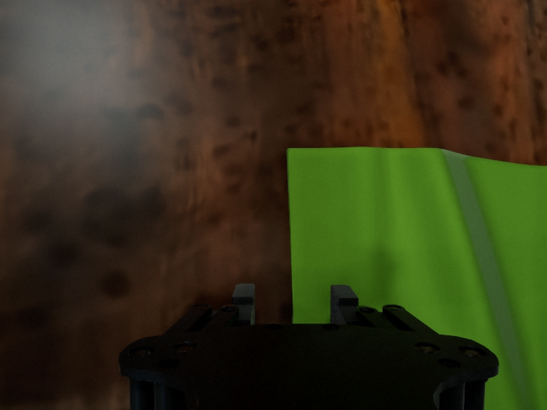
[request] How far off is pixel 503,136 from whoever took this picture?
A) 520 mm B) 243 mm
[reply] B
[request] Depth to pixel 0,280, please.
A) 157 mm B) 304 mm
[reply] A
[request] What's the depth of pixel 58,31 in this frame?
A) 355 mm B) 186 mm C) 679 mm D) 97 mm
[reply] B
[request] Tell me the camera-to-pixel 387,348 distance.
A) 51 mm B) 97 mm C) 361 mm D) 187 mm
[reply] B
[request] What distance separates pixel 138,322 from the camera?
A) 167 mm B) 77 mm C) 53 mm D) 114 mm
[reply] A
